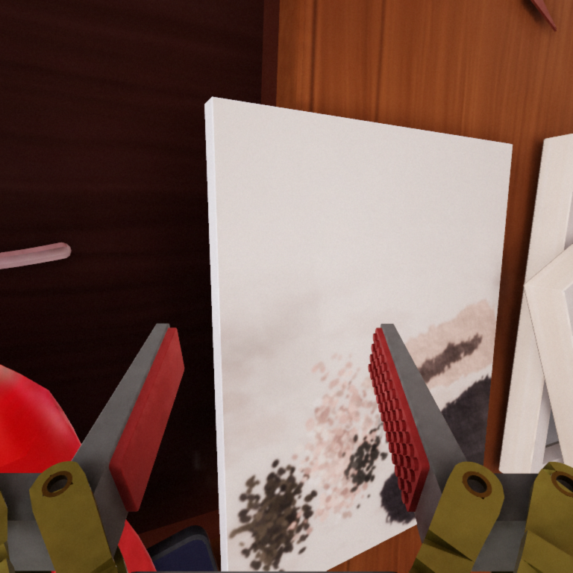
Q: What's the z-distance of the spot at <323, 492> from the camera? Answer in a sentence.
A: The spot at <323, 492> has a depth from the camera of 21.5 cm.
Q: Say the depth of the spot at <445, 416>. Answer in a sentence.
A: The depth at the spot at <445, 416> is 25.7 cm.
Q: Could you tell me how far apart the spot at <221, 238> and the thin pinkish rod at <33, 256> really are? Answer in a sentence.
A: The vector from the spot at <221, 238> to the thin pinkish rod at <33, 256> has a length of 9.7 cm.
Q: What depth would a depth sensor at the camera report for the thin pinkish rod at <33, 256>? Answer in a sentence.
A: The thin pinkish rod at <33, 256> is at a depth of 18.4 cm.
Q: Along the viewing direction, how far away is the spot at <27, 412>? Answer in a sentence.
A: The depth at the spot at <27, 412> is 13.3 cm.
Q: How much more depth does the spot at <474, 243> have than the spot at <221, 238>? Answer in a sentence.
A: The depth of the spot at <474, 243> exceeds that of the spot at <221, 238> by 8.0 cm.
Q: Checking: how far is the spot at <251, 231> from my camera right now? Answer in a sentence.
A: The distance from the camera to the spot at <251, 231> comes out to 17.1 cm.
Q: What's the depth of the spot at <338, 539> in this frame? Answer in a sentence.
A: Along the camera's viewing axis, the spot at <338, 539> is 22.6 cm out.
